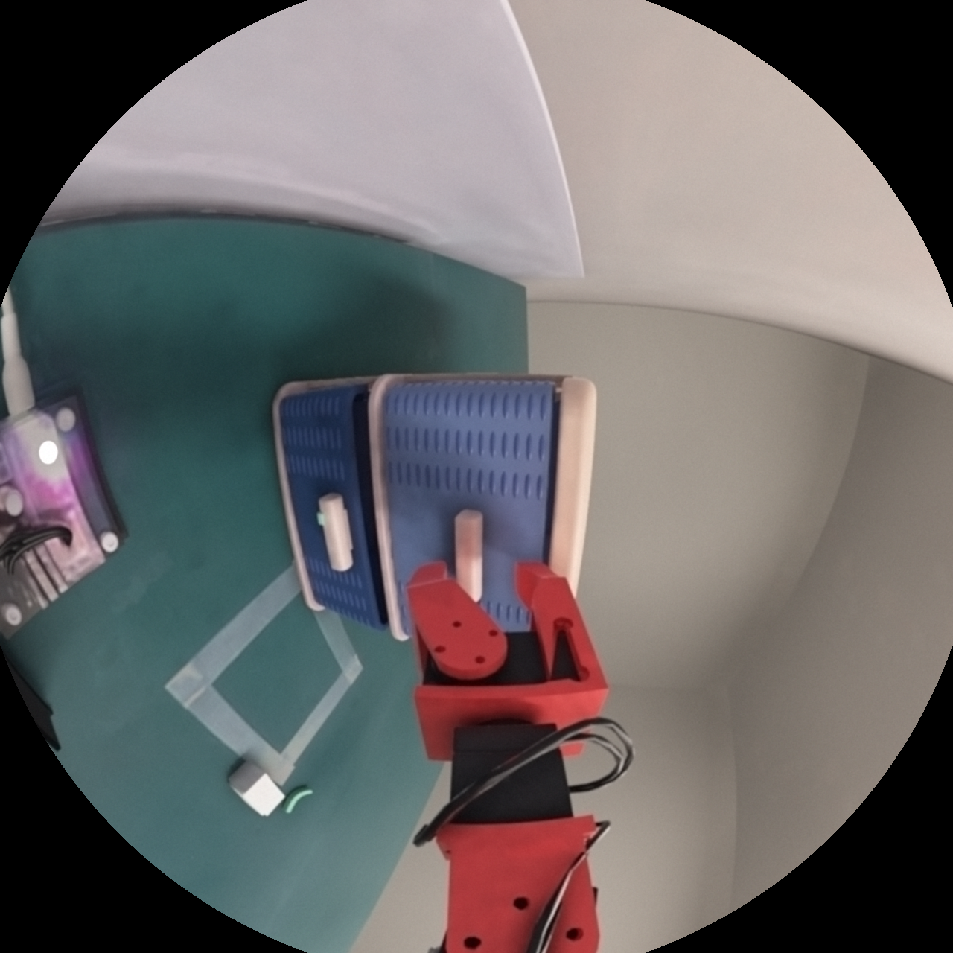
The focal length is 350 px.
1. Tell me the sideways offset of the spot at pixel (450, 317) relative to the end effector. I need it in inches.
Maybe 1.1 inches to the left.
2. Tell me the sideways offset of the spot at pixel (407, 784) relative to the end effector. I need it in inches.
Maybe 3.5 inches to the left.
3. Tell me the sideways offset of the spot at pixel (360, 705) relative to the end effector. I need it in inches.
Maybe 3.8 inches to the left.
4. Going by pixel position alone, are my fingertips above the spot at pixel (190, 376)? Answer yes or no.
No.
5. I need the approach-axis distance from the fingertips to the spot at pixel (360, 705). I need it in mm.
Roughly 58 millimetres ahead of the tips.
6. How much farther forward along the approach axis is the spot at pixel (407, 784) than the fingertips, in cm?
I'd say 7.5 centimetres.
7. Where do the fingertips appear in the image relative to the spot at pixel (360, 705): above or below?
The fingertips appear above the spot at pixel (360, 705) in the image.
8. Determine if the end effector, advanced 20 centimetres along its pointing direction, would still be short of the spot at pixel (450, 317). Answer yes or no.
yes
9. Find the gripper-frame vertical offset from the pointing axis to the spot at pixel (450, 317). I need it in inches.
You'd move 5.0 inches up.
